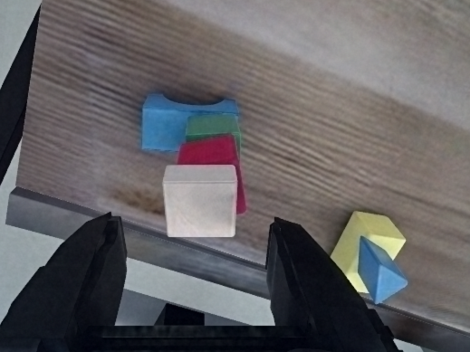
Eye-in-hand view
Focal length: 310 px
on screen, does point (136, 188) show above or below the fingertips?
above
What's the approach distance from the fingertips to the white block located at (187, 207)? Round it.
2 cm
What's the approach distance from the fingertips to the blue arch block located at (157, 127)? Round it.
9 cm
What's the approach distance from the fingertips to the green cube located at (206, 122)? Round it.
8 cm
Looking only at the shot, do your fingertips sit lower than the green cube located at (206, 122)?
yes
